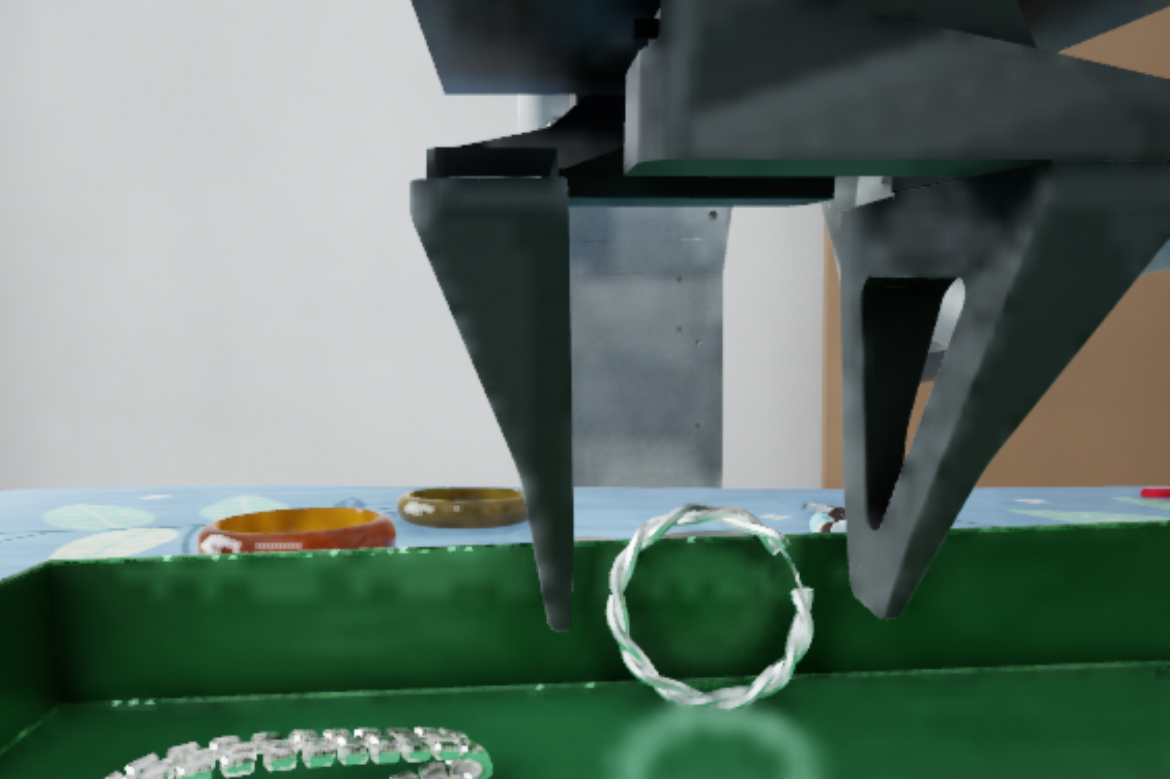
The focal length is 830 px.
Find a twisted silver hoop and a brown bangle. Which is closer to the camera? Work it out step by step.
Twisted silver hoop: pixel (775, 682), depth ≈ 16.7 cm
Brown bangle: pixel (504, 510), depth ≈ 40.9 cm
Depths: 16.7 < 40.9
Answer: twisted silver hoop
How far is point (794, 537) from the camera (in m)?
0.181
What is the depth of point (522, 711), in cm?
16.9
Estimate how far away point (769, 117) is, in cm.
10.5
